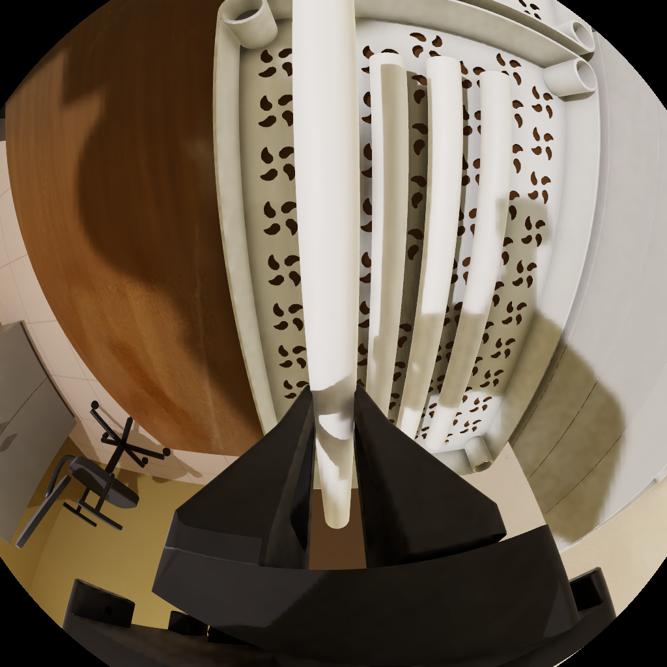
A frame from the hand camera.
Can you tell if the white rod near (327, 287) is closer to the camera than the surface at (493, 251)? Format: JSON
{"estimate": true}
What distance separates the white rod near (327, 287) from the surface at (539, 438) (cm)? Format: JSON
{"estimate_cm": 20.1}
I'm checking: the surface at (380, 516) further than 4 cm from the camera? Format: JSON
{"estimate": true}
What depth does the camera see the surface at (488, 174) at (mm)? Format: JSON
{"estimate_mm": 107}
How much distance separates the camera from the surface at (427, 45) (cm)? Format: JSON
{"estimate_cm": 8.1}
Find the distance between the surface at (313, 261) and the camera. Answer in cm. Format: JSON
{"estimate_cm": 7.0}
